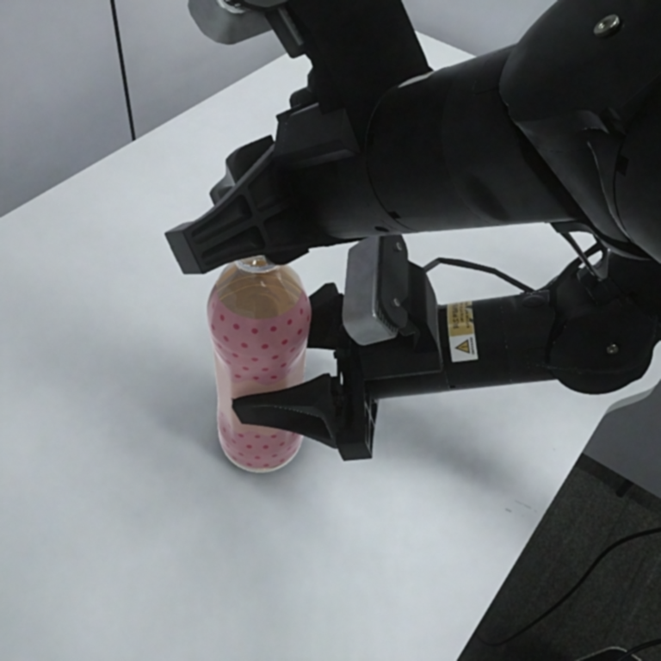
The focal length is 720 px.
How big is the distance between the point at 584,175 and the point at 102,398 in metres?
0.478

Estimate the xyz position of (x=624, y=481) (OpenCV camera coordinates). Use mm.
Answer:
(563, 289, 1372)

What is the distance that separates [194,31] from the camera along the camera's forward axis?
0.896 meters

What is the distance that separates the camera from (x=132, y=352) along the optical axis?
61.7 centimetres

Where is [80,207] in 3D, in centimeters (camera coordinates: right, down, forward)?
(-25.6, -12.5, 73.2)

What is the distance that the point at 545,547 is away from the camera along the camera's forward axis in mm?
1319

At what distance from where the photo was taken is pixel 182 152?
804mm

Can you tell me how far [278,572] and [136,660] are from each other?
0.349 feet

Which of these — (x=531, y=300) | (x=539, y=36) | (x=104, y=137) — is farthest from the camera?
(x=104, y=137)

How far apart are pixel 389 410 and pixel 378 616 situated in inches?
6.72

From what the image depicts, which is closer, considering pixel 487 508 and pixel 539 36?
pixel 539 36

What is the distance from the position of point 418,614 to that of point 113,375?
0.309 meters

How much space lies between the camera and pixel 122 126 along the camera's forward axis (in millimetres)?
912

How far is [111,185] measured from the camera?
2.488 feet

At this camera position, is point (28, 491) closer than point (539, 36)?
No

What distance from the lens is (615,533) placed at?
1.349 metres

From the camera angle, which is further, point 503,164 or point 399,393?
point 399,393

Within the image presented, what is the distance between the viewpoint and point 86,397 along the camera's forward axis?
584 millimetres

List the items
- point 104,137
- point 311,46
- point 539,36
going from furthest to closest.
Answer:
point 104,137 → point 311,46 → point 539,36

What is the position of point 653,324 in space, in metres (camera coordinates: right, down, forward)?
(0.183, -0.004, 0.406)

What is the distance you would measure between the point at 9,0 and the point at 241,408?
50.6 cm

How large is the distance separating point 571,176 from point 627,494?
4.477ft

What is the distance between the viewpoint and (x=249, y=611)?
1.585 feet
